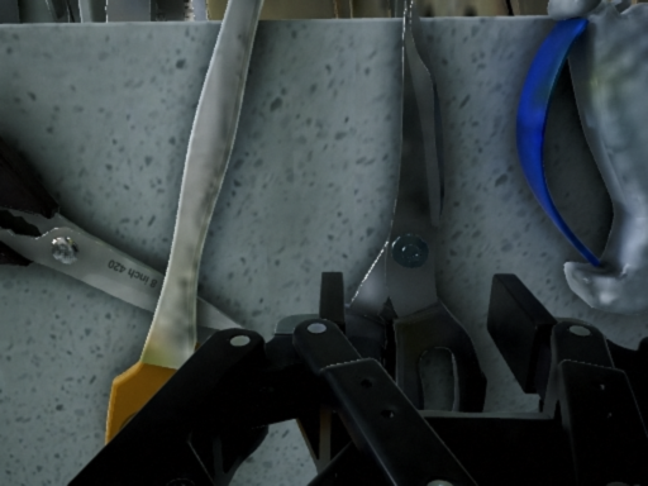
point column 386, row 46 lateral position vs fingertips: Left by 0.006 m
point column 204, row 148 L-R distance from jaws: Left by 0.080 m
hand-frame displacement to point column 141, row 347: Left by 0.125 m; down by 0.058 m; forward by 0.059 m
measured depth of the black handled poultry shears at column 399, row 356: 0.228 m
measured depth of point column 386, row 46: 0.200 m
fingers to point column 204, row 148 forward along the approach axis: 0.043 m
Up or down in image to aim the jaws at the black handled poultry shears at column 399, row 356: Down
